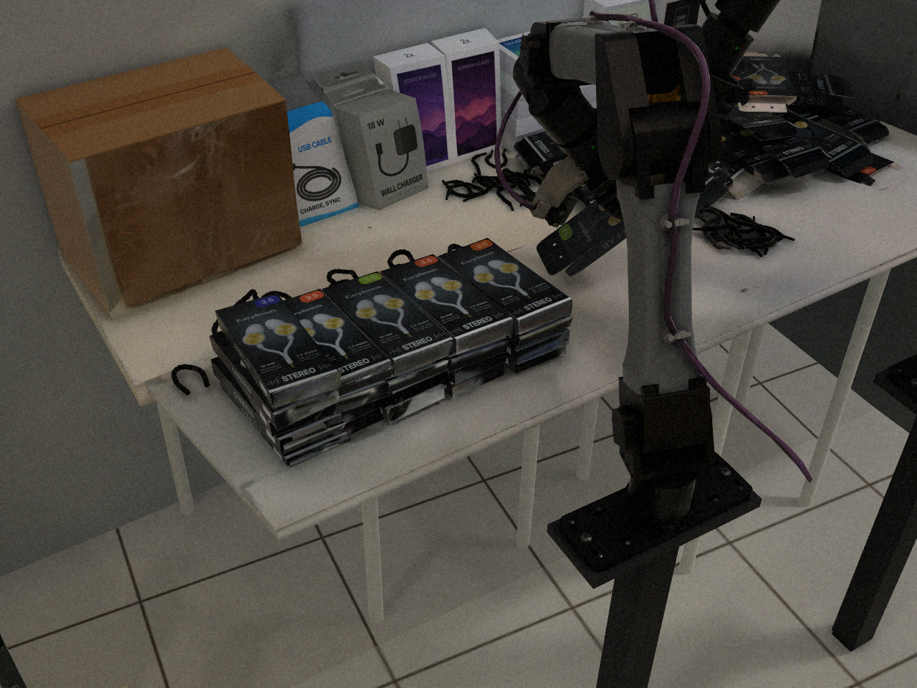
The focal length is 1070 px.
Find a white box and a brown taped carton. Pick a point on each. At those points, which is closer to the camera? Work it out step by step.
White box: at (479, 121), depth ≈ 161.1 cm
Brown taped carton: at (163, 173), depth ≈ 124.7 cm
Depths: 124.7 < 161.1
Answer: brown taped carton
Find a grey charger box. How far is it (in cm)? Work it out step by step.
Location: (390, 167)
Opposite edges: (356, 65), (404, 198)
Size in the image = √((404 - 356)² + (198 - 65)²) = 141 px
Real size ≈ 19.9 cm
Depth = focal length · real size / size in the image = 1070 · 19.9 / 141 = 151.0 cm
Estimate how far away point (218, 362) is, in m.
1.172
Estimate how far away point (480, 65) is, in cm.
156.8
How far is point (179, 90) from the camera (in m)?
1.297
